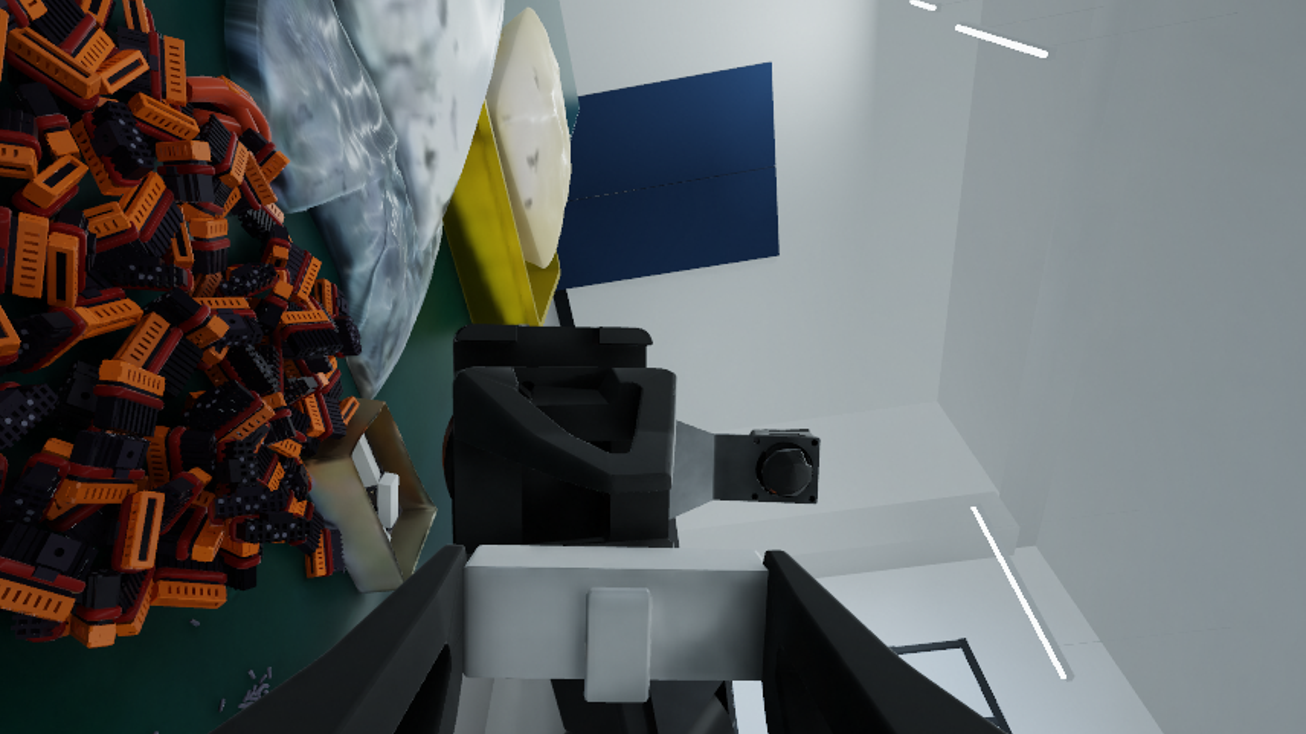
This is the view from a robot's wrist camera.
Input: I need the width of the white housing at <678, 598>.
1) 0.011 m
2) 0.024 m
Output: 2) 0.024 m
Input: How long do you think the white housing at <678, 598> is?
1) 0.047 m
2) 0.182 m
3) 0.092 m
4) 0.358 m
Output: 1) 0.047 m
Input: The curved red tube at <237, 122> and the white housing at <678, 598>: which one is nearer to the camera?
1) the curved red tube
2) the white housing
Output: 2) the white housing
